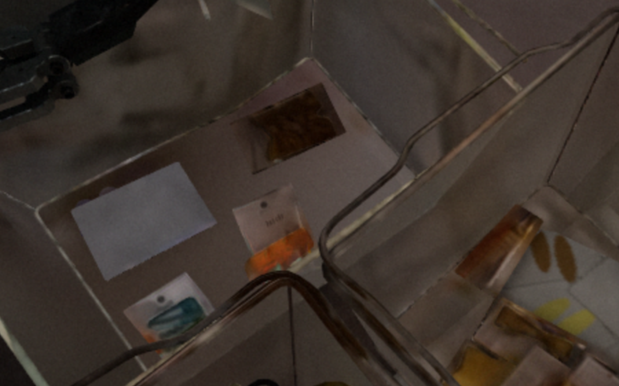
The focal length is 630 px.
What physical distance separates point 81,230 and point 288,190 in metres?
0.18

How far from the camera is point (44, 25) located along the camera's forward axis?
0.28m

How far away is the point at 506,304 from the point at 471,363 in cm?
5.2

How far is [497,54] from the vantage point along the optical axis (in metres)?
0.68

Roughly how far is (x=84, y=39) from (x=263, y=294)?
12.8cm

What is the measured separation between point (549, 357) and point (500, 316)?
46mm

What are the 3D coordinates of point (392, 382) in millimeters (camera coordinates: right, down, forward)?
(36, 82, 267)

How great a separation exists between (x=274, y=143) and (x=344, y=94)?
0.307 ft

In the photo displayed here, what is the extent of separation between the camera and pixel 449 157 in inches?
12.47

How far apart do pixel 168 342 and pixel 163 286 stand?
0.30 m

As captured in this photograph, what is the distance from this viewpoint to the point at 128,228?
1.924 feet

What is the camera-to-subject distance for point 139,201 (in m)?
0.60

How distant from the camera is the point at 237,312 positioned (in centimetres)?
28.4

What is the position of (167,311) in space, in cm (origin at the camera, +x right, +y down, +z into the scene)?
(-12.0, 10.2, 55.9)

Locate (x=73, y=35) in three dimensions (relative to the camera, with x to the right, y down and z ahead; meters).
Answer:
(-0.092, -0.062, 0.269)

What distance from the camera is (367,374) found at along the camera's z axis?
0.890 ft

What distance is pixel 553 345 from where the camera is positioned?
1.324ft

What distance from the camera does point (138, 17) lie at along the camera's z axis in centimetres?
27.3
